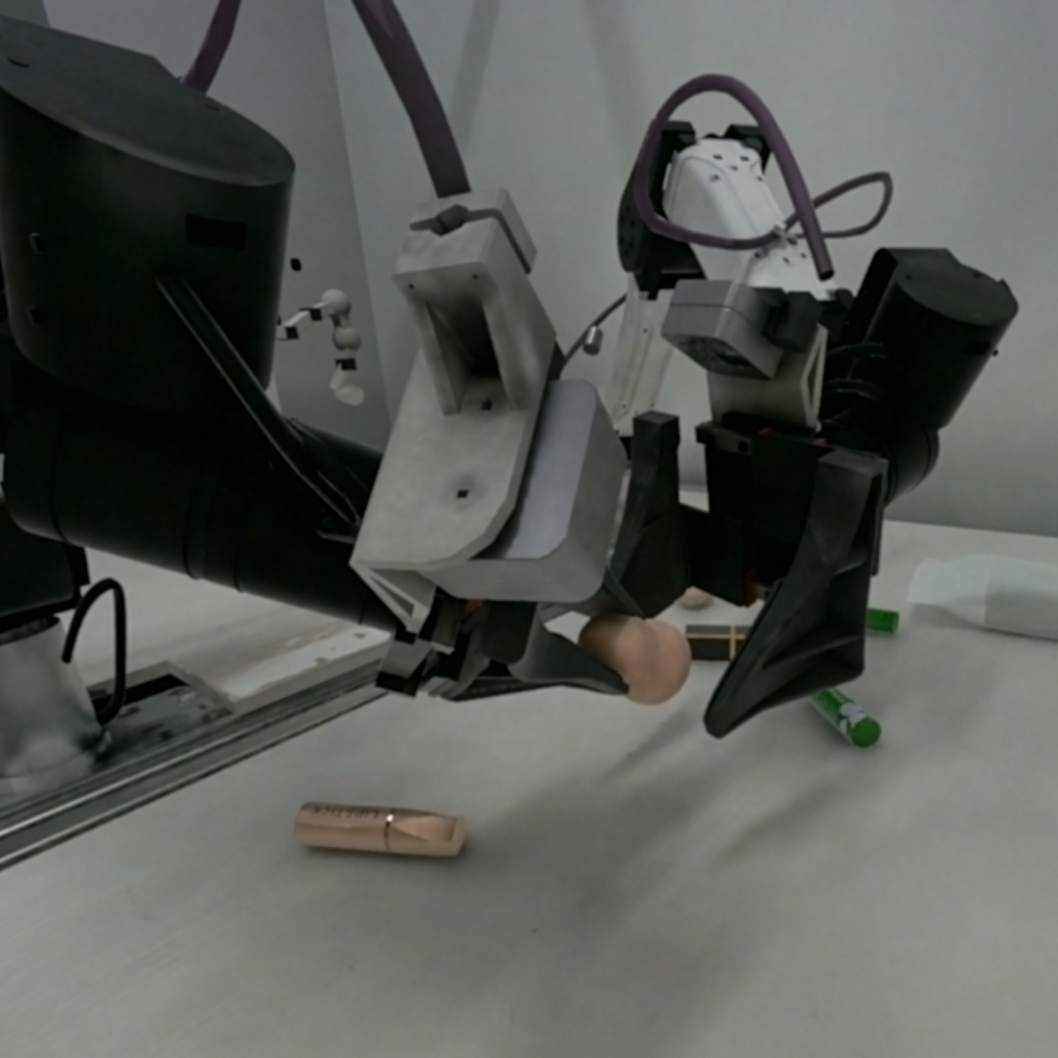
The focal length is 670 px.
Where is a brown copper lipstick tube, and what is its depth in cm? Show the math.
Pixel: (415, 838)
Opposite edges: (384, 828), (464, 836)
Span in the image = sqrt((464 - 384)^2 + (836 - 828)^2) = 80 px
Actual span: about 3.7 cm
Distance = focal length * actual span / span in the image = 670 * 3.7 / 80 = 31.0 cm
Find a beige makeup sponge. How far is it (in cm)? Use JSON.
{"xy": [644, 661], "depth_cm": 28.5}
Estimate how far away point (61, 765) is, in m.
0.410
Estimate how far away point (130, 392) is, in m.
0.159
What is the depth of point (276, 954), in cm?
27.6
